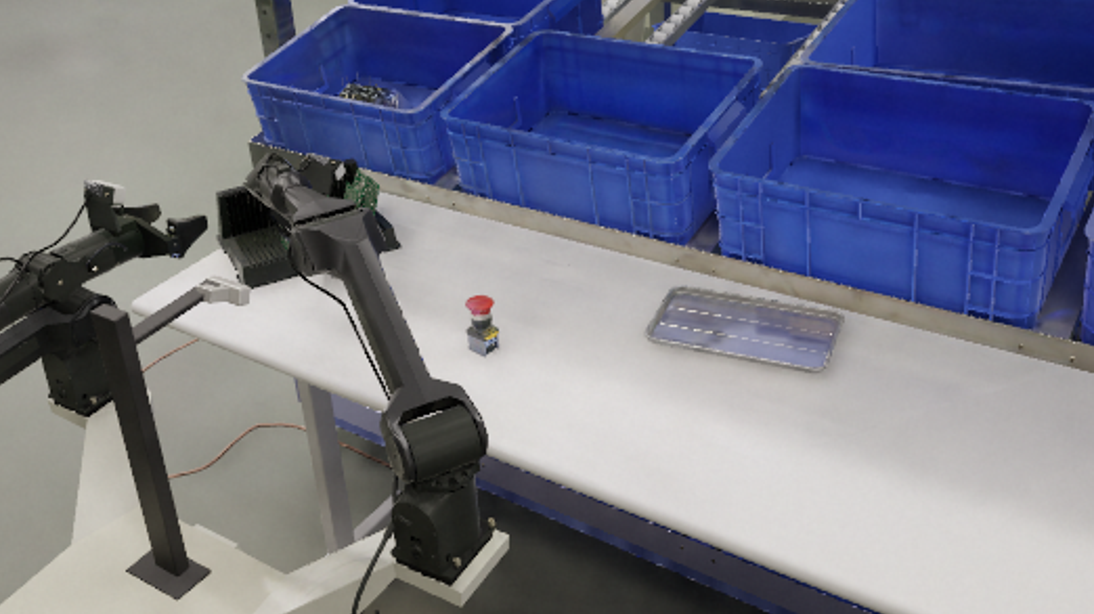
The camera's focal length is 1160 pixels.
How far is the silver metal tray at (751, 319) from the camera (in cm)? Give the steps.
Physical size ≈ 23.6 cm
Edge pixels: (656, 313), (835, 343)
Apparent size = √((835 - 656)² + (343 - 313)²) = 181 px
Depth = focal length × physical size / apparent size = 1160 × 23.6 / 181 = 151.2 cm
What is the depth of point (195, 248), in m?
3.595
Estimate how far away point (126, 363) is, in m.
1.224
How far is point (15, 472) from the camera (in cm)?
268.1
